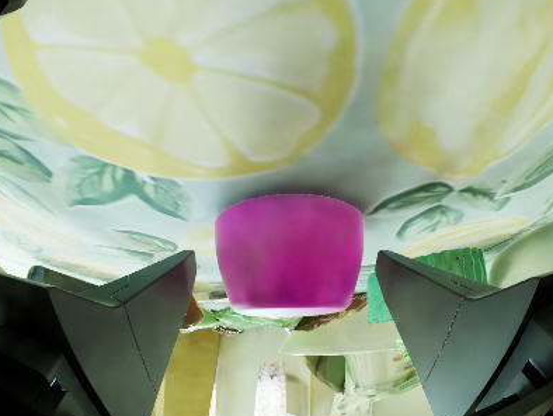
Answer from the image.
**Question:** Determine the additional camera distance of the spot at pixel (194,338) over the purple cup near (301,269). Use mm. Answer in JSON.
**Answer:** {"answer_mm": 412}

**Question:** How far is it from the spot at pixel (97,94) over to the purple cup near (301,269), in mm? Answer in JSON.
**Answer:** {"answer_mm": 69}

**Question:** Which one is closer to the lens, the spot at pixel (462,205) or the spot at pixel (425,384), in this image? Answer in JSON.
**Answer:** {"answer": "spot at pixel (425,384)"}

